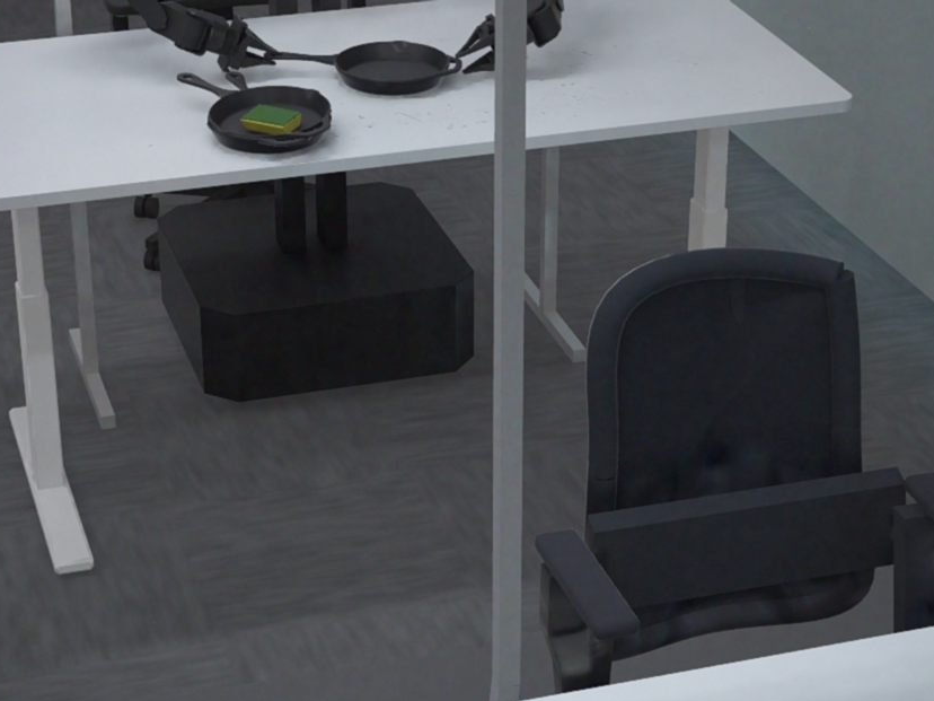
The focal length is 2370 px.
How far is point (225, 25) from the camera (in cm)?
449.1
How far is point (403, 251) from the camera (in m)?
5.236
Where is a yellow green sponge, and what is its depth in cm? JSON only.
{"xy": [261, 120], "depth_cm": 425.2}
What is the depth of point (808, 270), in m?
3.188
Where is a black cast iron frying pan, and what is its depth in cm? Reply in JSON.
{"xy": [405, 73], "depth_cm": 458.0}
